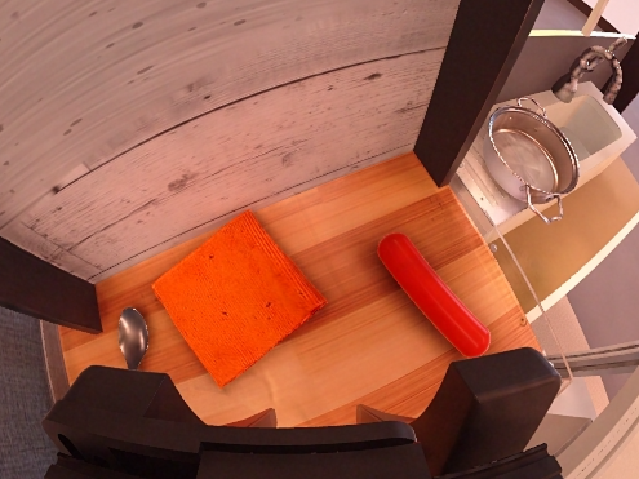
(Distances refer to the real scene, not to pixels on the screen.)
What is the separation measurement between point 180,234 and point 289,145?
0.114 m

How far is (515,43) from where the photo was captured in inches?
4.89

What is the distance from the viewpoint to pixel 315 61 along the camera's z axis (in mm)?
151

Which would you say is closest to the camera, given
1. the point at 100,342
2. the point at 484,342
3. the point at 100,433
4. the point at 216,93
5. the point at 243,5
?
the point at 100,433

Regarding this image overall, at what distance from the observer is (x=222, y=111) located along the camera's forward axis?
0.156 meters

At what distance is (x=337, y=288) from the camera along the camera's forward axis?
0.236 m

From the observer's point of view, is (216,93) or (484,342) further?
(484,342)

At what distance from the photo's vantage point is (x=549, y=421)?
0.403 m

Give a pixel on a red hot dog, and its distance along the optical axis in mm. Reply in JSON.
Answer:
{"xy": [398, 243], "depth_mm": 220}

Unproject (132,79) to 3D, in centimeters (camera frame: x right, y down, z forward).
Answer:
(-8.3, -7.1, 11.2)

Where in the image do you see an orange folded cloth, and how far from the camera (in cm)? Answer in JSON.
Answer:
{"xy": [223, 276], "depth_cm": 23.0}

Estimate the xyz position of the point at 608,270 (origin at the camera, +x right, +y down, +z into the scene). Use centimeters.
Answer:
(94.9, 10.1, 74.1)

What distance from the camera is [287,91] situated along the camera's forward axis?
16.3cm

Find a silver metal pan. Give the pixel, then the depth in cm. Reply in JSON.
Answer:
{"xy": [522, 147], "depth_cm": 25.8}

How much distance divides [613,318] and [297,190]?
42.36 inches

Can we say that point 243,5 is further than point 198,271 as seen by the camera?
No

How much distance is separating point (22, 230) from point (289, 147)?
0.630 feet

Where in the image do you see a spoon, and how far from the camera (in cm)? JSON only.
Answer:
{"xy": [136, 324], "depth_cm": 22.4}

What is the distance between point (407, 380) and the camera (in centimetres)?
20.9

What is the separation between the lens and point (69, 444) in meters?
0.035

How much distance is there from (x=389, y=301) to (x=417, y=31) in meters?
0.185
